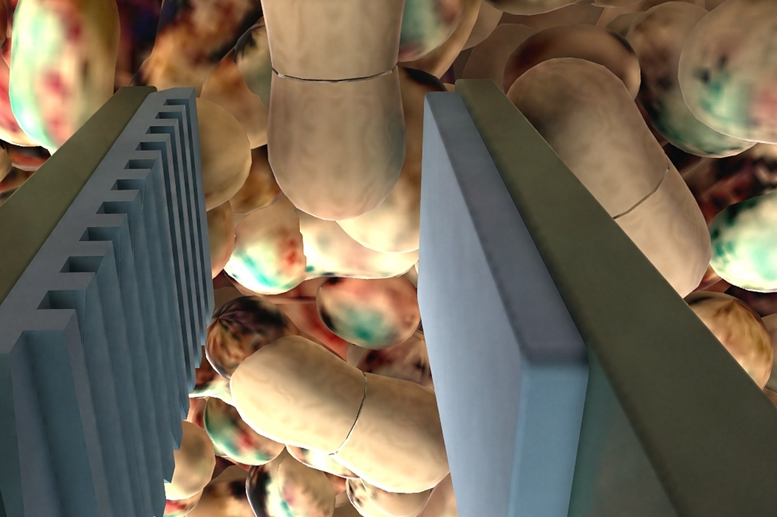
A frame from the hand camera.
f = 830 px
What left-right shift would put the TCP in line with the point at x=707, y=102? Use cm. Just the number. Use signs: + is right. 4.0
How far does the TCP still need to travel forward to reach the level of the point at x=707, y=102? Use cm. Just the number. 0.6
